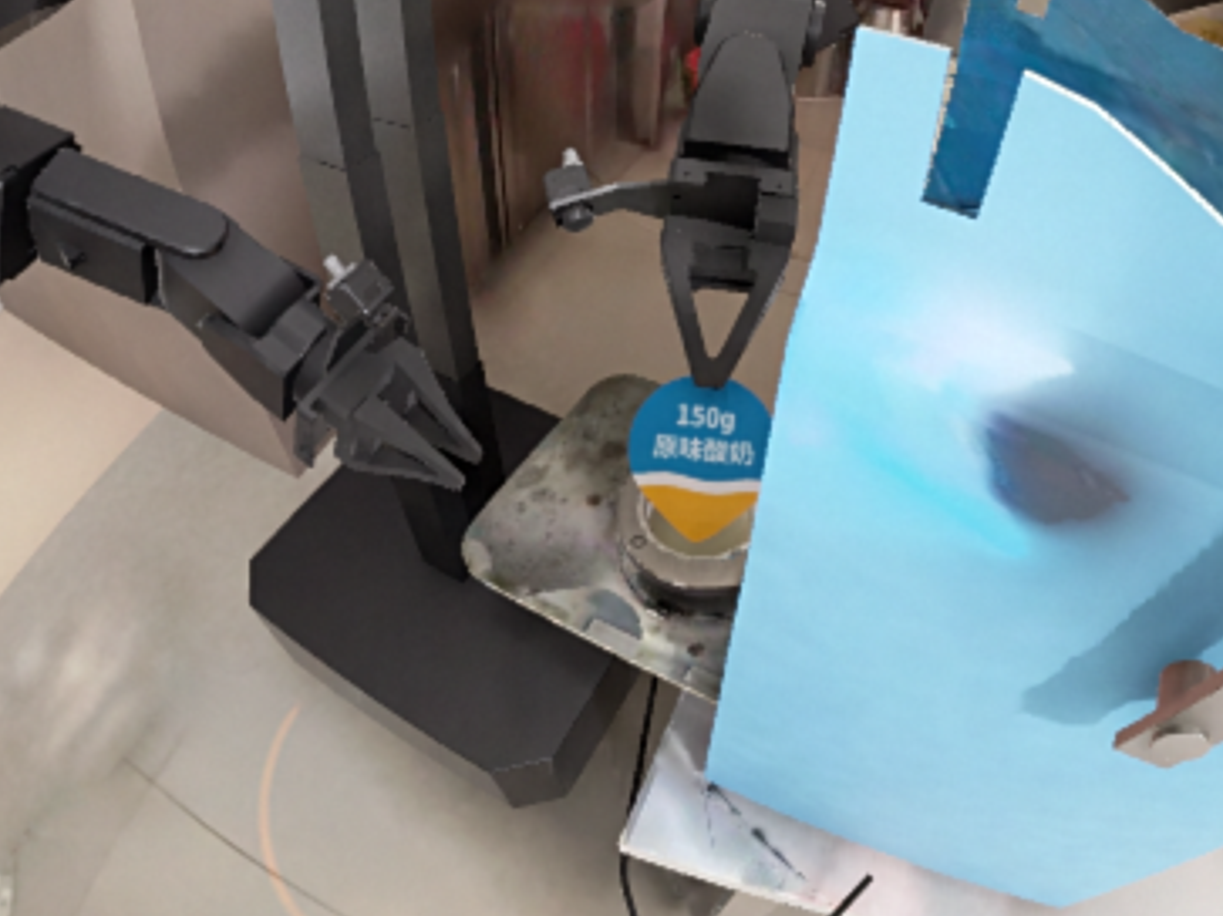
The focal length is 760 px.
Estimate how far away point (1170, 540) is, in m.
0.152
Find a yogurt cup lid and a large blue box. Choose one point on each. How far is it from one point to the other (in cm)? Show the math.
Yogurt cup lid: at (678, 422), depth ≈ 38.0 cm
Large blue box: at (1009, 520), depth ≈ 17.2 cm
Offset across the image ≈ 9.3 cm
Depth offset = 38.0 − 17.2 = 20.8 cm
Straight-line distance = √(offset across the image² + depth offset²) = √(9.3² + 20.8²) = 22.8 cm
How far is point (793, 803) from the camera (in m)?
0.384
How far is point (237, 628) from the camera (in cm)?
117.9
